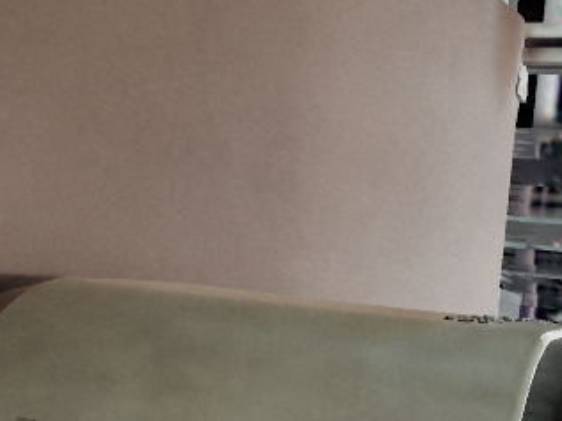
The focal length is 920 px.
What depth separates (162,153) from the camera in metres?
0.362

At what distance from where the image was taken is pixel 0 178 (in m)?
0.287

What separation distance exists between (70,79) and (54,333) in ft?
0.335

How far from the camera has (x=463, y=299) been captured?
0.768 meters

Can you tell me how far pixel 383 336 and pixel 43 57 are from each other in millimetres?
152

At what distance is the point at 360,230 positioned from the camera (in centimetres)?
55.1

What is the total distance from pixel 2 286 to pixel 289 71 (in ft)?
0.682

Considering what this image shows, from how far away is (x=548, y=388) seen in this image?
193 millimetres

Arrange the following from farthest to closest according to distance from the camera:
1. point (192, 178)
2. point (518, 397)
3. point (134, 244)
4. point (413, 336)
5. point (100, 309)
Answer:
point (192, 178) > point (134, 244) > point (100, 309) > point (413, 336) > point (518, 397)

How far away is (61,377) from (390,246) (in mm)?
388

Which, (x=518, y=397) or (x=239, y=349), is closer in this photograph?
(x=518, y=397)

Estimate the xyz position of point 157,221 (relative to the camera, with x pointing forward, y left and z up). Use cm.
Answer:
(36.2, 4.8, -0.4)

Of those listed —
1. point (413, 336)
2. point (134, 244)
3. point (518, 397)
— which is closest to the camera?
point (518, 397)

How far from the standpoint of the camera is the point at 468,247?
2.535 ft

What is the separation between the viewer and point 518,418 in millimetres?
186

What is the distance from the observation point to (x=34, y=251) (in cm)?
30.2

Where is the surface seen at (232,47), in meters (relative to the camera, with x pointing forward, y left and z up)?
(0.404, 0.021, 0.071)

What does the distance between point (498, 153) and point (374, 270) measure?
319mm

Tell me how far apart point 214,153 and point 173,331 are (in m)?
0.172

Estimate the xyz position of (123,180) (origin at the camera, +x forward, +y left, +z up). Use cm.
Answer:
(34.1, 5.7, 1.1)

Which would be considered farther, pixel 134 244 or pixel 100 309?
pixel 134 244

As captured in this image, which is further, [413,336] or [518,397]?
[413,336]

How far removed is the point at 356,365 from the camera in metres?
0.209
